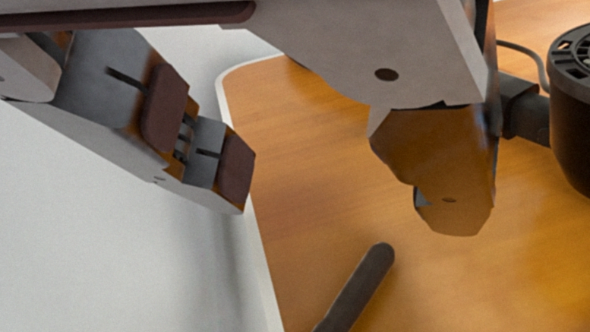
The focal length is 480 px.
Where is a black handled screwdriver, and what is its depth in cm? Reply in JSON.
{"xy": [333, 322], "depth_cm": 25.4}
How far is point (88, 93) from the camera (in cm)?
15.1
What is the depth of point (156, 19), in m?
0.084
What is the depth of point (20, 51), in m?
0.119
